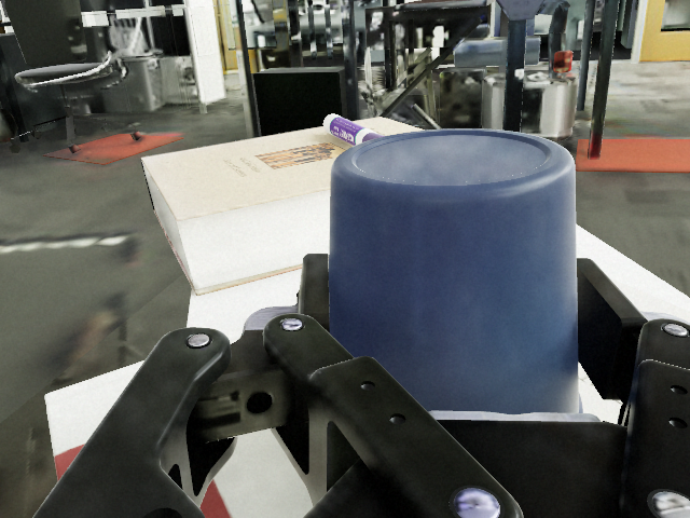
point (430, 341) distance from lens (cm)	12.4
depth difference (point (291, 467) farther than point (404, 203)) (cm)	6.4
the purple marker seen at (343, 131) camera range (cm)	49.1
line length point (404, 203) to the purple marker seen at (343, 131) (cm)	38.7
